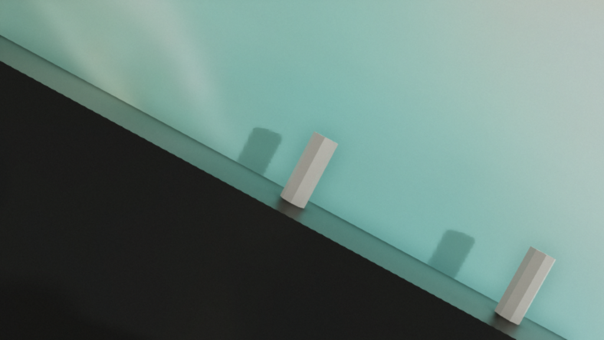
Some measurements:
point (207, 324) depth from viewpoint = 0.140 metres.
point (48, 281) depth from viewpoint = 0.143 metres.
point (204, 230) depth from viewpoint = 0.139 metres.
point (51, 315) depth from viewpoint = 0.143 metres.
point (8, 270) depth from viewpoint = 0.143 metres.
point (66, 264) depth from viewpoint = 0.142 metres.
